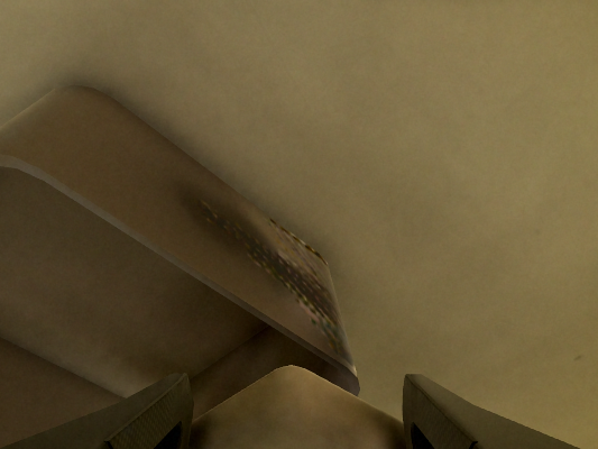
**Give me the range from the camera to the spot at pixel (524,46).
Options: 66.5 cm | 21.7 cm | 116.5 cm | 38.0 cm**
21.7 cm

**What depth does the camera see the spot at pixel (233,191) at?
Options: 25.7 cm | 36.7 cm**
25.7 cm

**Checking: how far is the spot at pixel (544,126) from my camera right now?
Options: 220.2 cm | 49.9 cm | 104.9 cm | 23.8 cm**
23.8 cm

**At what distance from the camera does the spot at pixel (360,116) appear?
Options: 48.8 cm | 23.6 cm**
23.6 cm

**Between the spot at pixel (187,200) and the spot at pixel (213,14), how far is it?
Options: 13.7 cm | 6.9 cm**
6.9 cm

